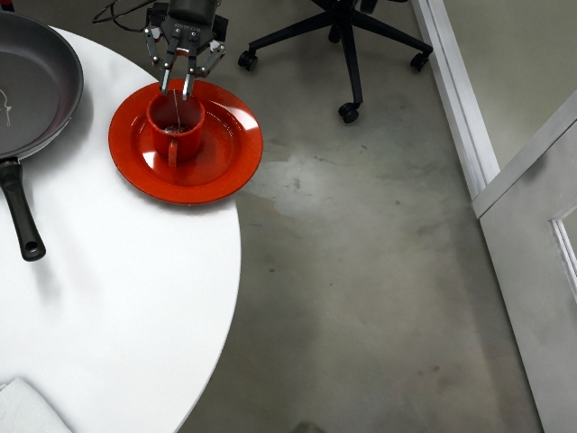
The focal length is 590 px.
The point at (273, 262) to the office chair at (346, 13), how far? Roughly 0.95 m
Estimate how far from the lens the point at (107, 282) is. Roughly 0.88 m
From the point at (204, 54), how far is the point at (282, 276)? Roughly 0.88 m
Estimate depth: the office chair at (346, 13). Roughly 2.09 m
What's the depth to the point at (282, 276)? Roughly 1.75 m
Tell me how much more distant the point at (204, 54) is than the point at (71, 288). Roughly 1.24 m
